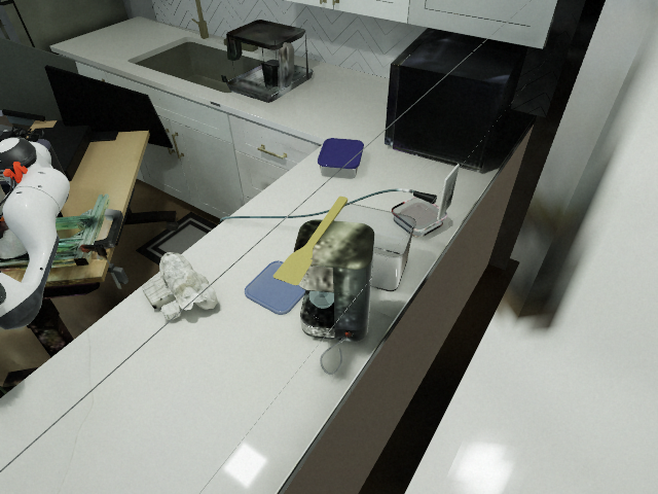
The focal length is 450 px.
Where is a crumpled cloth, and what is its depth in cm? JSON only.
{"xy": [171, 265], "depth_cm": 114.8}
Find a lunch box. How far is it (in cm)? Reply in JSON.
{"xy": [346, 173], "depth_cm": 154.8}
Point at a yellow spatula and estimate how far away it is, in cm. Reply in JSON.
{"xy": [292, 276], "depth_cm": 88.4}
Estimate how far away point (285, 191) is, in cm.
152.3
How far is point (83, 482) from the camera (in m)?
0.860
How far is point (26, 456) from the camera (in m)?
0.898
